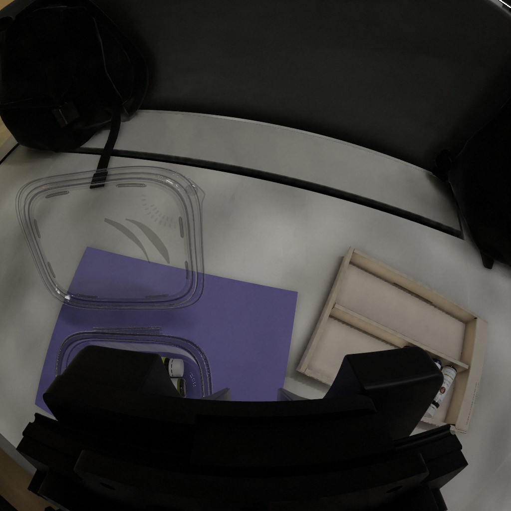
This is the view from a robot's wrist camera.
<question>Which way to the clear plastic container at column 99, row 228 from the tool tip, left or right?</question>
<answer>left</answer>
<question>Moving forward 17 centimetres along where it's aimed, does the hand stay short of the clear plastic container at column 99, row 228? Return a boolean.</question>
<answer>false</answer>
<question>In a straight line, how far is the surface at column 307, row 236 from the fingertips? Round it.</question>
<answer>27 centimetres</answer>
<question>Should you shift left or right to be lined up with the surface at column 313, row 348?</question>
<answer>right</answer>
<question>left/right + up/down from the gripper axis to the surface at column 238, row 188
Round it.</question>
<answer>3 centimetres left; 9 centimetres up</answer>
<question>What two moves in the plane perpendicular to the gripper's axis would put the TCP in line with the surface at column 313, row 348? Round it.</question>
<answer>7 centimetres right; 7 centimetres down</answer>
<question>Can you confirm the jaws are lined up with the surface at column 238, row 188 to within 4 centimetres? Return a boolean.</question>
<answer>false</answer>
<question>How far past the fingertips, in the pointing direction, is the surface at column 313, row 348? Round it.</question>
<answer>12 centimetres</answer>
